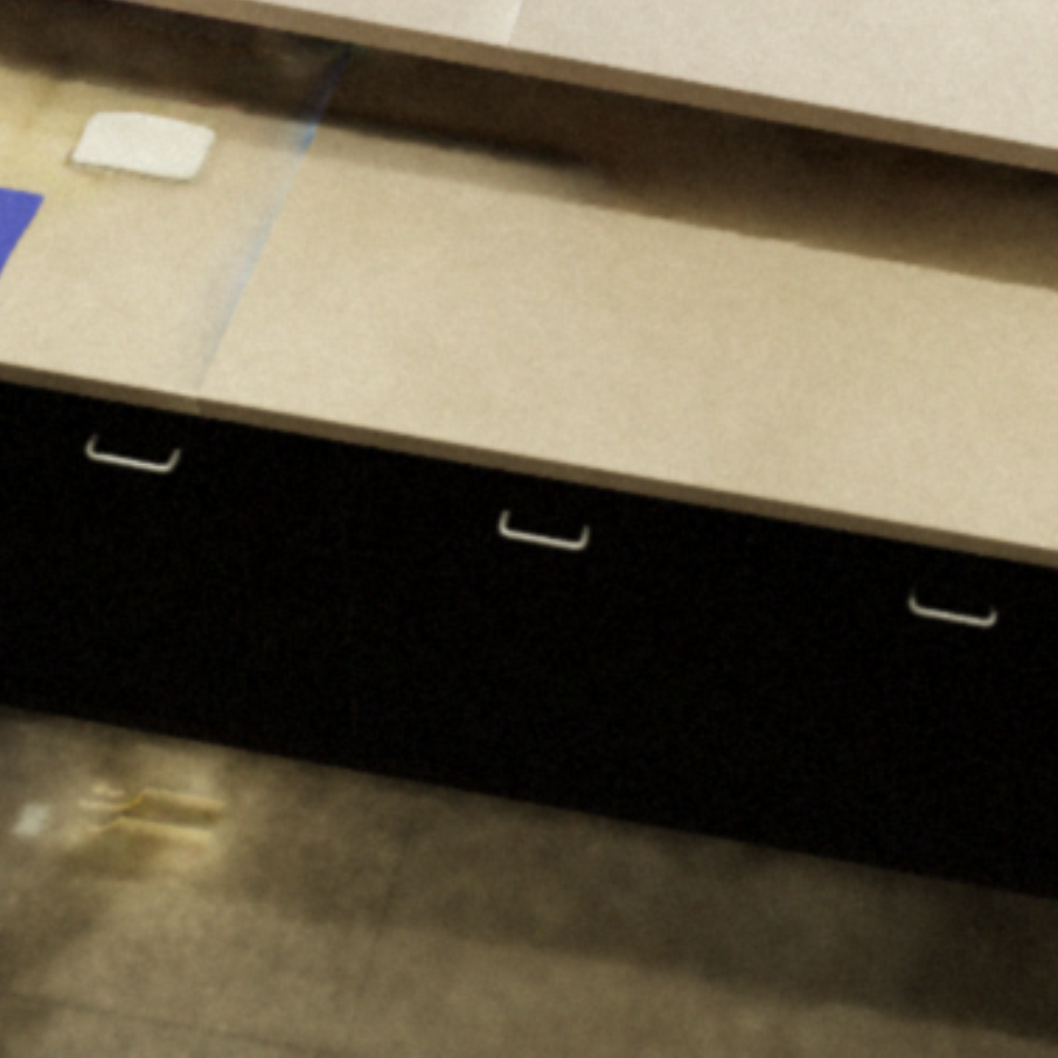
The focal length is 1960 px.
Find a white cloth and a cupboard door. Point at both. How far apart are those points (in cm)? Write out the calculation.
White cloth: at (105, 147), depth ≈ 242.4 cm
Cupboard door: at (885, 683), depth ≈ 245.9 cm
Gap in the image plane ≈ 117.5 cm
Depth gap = 245.9 - 242.4 = 3.5 cm
Straight-line distance = √(gap in the image plane² + depth gap²) = √(117.5² + 3.5²) = 117.6 cm
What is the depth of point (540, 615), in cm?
244.6
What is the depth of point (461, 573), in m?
2.40
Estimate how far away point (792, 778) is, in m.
2.66
